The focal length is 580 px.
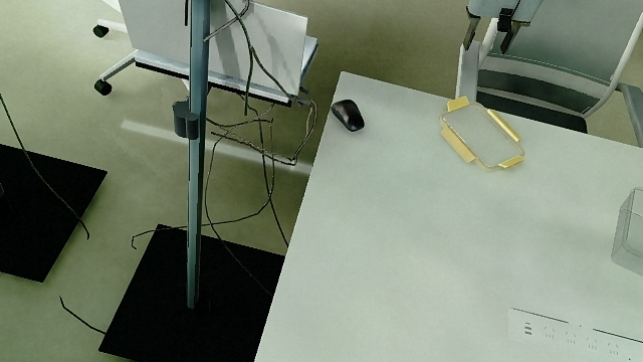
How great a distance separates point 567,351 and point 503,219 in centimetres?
30.1

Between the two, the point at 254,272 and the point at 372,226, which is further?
the point at 254,272

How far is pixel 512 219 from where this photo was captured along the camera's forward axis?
1264mm

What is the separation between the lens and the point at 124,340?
1.69 metres

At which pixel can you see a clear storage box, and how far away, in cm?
(472, 132), 139.6 cm

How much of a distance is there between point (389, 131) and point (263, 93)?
348 millimetres

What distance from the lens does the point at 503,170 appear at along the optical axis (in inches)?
53.27

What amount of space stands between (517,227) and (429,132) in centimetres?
31.0

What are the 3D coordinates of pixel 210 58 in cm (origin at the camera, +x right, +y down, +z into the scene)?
(-22.0, -24.2, 114.1)

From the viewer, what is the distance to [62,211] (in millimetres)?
1924

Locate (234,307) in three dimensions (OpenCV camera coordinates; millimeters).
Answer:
(-272, 394, 1802)

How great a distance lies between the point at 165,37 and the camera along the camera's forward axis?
3.668ft

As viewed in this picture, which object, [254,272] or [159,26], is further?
[254,272]

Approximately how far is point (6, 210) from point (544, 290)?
1634 millimetres

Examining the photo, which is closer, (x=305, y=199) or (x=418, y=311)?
(x=418, y=311)

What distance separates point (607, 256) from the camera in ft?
4.06

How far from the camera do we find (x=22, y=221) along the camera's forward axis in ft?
6.17

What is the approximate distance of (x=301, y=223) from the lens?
117.6cm
